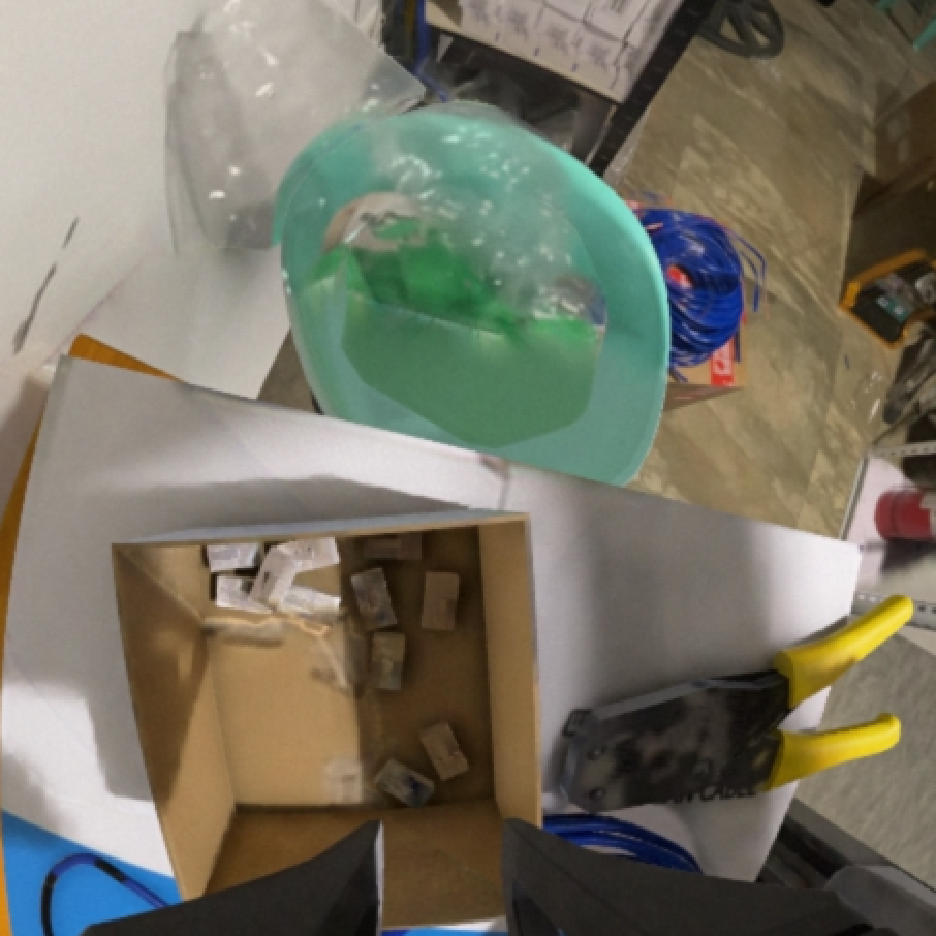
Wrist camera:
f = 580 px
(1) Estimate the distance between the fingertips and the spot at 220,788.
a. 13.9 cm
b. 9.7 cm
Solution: a
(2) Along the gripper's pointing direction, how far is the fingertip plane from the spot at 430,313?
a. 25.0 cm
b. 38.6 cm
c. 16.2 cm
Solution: b
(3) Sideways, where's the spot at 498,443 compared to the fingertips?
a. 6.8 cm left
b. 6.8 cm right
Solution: b
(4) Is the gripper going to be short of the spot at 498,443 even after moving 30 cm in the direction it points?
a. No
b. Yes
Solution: b
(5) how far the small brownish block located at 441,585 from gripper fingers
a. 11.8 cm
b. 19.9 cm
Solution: a
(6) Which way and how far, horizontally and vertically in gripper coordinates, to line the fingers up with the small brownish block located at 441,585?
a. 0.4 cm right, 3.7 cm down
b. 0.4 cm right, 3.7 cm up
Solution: b
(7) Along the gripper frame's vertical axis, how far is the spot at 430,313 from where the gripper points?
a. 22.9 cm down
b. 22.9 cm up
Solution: b
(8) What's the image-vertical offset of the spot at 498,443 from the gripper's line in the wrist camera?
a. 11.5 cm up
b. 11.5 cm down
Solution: a
